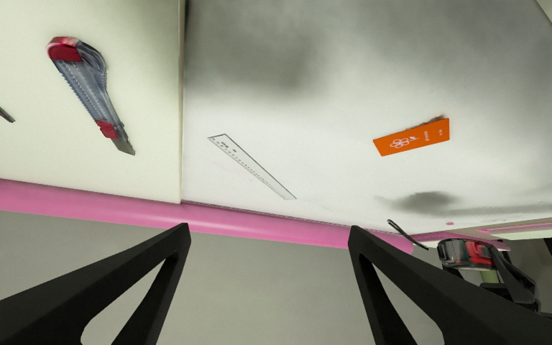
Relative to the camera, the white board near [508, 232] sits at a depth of 27.7 inches.
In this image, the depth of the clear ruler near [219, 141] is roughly 12.4 inches.
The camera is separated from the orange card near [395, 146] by 11.8 inches.
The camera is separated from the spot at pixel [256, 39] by 7.0 inches.
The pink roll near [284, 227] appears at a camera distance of 27.2 inches.
